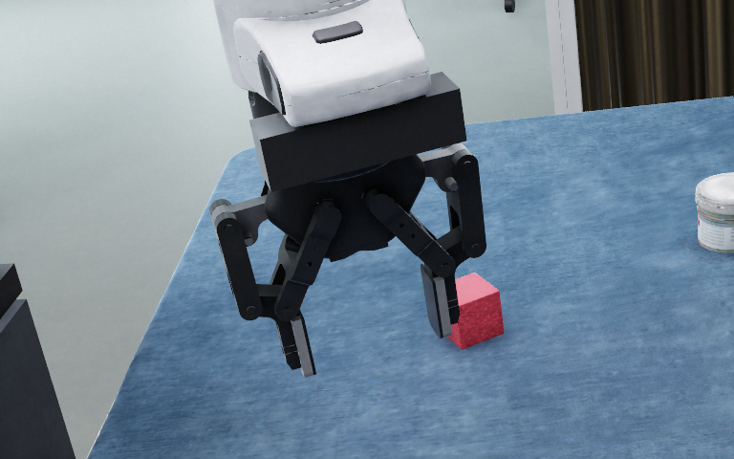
Of the spot at (15, 446) and the spot at (397, 202), the one sitting further away is the spot at (15, 446).
Measured from the camera, the spot at (402, 192) is 63.0 cm away.
Along the camera's viewing axis, the spot at (222, 209) is 61.8 cm out.
The camera depth at the spot at (390, 88) is 52.1 cm.
